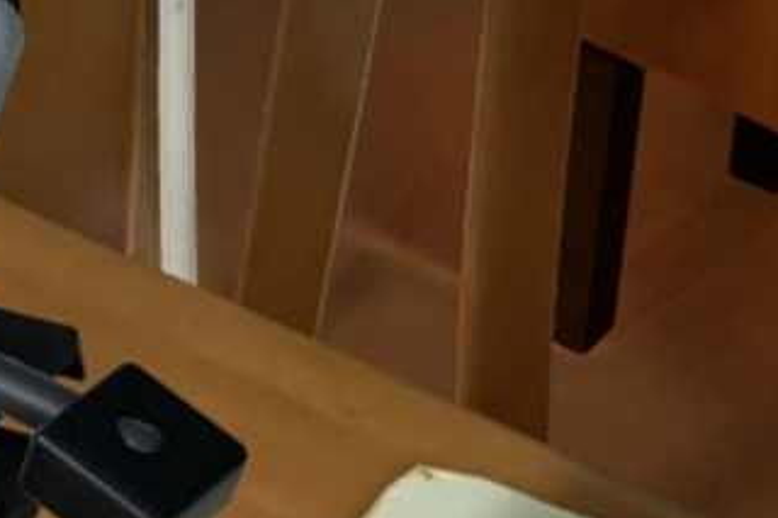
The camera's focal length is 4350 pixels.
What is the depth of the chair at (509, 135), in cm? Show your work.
Physical size ≈ 3.8 cm
Opposite edges: (474, 132), (568, 141)
Apparent size = sqrt((568 - 474)^2 + (141 - 132)^2) = 94 px
Depth = focal length * physical size / apparent size = 4350 * 3.8 / 94 = 175.9 cm
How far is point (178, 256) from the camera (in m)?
2.522
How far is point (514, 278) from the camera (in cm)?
175.8
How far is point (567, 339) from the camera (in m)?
2.689
